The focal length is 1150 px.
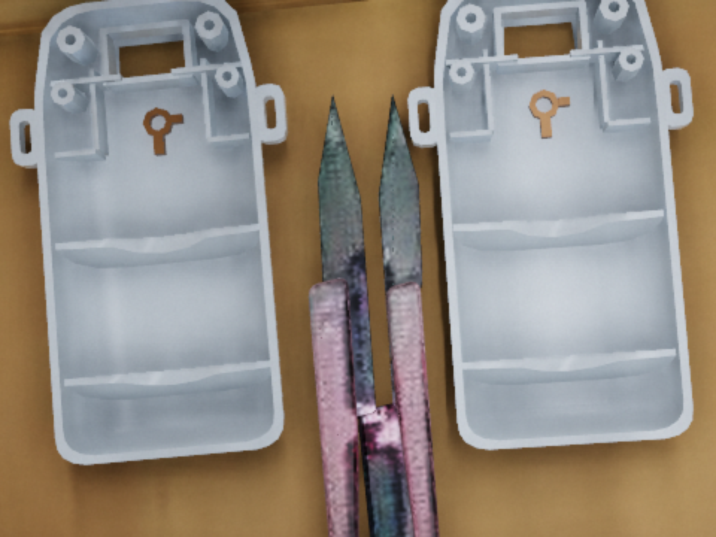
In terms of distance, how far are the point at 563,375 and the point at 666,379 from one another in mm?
19

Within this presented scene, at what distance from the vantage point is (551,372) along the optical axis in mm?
217

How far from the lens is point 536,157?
22.6 centimetres

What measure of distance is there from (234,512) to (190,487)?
0.010m

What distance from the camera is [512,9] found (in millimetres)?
221

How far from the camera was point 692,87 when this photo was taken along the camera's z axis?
0.742ft

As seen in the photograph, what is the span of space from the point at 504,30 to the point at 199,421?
0.323 feet

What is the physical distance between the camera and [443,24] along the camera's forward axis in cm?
21.8

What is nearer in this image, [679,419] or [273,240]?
[679,419]

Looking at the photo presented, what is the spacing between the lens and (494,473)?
22.2 cm

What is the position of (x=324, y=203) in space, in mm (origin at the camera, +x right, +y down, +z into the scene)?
(-7, -13, 224)

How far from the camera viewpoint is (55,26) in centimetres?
22.3

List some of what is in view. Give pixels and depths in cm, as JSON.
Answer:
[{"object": "pink thread snips", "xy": [404, 439], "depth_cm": 21.7}]

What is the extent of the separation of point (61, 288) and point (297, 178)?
0.166ft

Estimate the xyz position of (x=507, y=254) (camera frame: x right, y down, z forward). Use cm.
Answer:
(2.9, -0.3, 22.4)

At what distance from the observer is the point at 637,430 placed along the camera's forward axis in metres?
0.210
